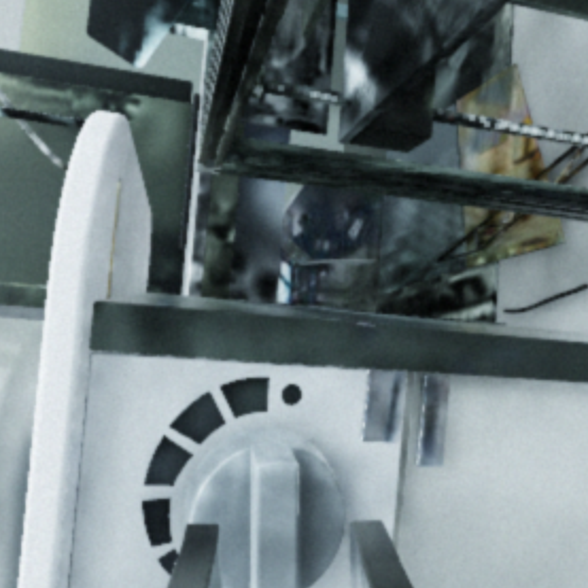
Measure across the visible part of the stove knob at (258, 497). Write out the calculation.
Actual size ≈ 4.3 cm
Edges: (226, 439), (309, 587)
Size in pixels = sqrt((309 - 226)^2 + (587 - 439)^2) = 170 px
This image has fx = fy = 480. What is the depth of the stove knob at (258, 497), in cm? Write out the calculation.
Depth = focal length * actual size / size in pixels = 480 * 4.3 / 170 = 12.1 cm
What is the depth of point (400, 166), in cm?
39.8
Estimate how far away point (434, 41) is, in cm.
21.5
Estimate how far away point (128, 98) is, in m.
0.664
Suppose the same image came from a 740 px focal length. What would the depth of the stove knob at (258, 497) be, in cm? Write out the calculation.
Depth = focal length * actual size / size in pixels = 740 * 4.3 / 170 = 18.7 cm
